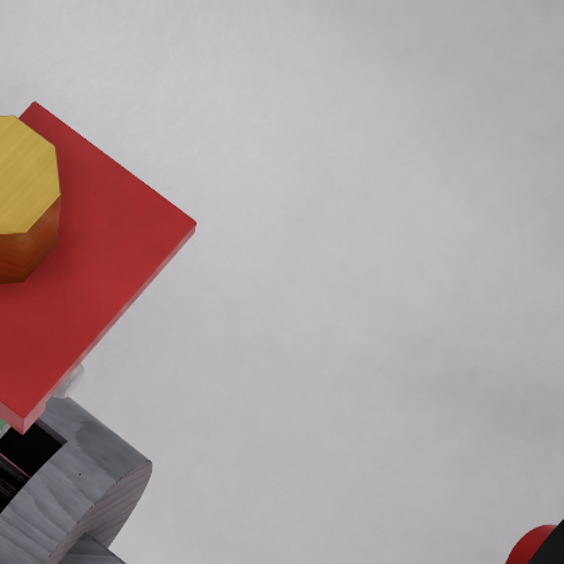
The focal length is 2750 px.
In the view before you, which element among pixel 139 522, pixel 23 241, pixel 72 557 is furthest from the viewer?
pixel 139 522

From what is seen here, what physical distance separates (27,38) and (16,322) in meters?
0.319

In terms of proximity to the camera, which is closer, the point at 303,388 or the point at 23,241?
the point at 23,241

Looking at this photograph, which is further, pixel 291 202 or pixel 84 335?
pixel 291 202

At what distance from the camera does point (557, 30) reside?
80.0cm

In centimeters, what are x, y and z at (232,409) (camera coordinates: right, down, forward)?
(-1.3, 3.4, 74.2)

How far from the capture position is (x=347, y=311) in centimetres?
75.7

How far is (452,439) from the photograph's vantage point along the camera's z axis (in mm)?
746

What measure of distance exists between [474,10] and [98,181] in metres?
0.333

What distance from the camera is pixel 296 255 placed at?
763 millimetres

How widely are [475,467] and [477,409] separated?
1.7 cm

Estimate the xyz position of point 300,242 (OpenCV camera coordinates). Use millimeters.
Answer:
(5, -11, 764)

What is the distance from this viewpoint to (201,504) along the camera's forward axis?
731 mm

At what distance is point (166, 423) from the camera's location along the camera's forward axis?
2.424 ft

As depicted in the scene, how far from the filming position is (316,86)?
30.88 inches

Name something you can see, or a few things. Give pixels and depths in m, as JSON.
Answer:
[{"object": "red plate yellow knob", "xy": [3, 203], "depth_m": 0.457}]

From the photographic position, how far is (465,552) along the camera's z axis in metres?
0.733

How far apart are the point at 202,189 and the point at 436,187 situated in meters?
0.066
